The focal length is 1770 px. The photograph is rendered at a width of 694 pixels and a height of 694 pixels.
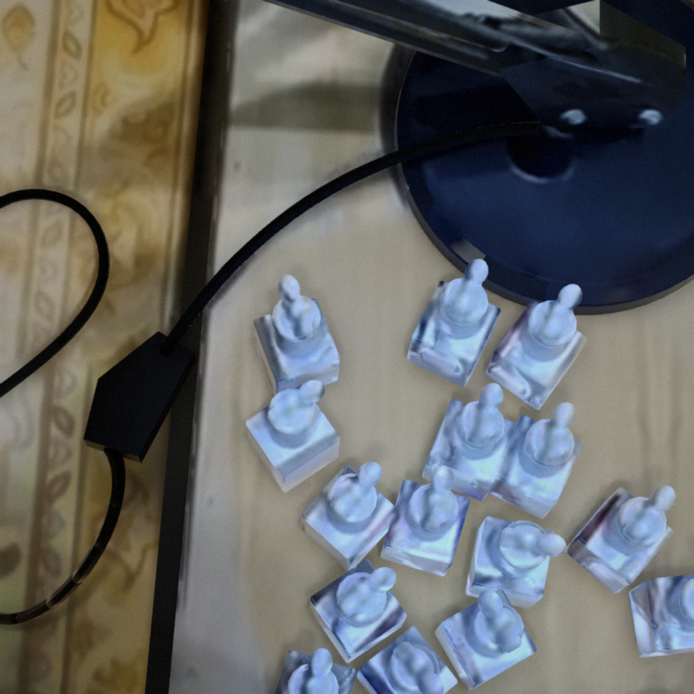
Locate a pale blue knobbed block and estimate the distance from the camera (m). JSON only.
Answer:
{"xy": [364, 517], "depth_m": 0.575}

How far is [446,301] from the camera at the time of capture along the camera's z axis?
59.3 cm

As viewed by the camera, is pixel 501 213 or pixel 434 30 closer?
pixel 434 30

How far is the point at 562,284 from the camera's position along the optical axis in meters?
0.641

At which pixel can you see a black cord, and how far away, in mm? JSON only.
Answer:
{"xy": [152, 377], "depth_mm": 662}

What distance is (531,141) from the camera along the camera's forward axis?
0.651 meters

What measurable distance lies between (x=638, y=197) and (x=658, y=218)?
0.41 inches

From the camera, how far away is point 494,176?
0.648 meters

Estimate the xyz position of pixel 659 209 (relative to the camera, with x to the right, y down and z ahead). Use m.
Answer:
(0.114, -0.050, 0.647)

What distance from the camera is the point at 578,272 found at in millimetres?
641

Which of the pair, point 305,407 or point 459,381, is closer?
point 305,407

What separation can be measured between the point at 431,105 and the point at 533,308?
8.9cm

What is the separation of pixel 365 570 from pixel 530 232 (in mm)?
139

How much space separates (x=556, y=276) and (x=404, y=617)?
137 millimetres

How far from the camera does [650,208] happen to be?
2.122ft

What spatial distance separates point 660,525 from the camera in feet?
1.866

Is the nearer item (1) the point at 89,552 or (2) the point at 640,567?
(2) the point at 640,567

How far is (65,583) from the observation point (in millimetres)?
758

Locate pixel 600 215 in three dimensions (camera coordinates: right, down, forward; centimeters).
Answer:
(9.2, -4.8, 64.5)
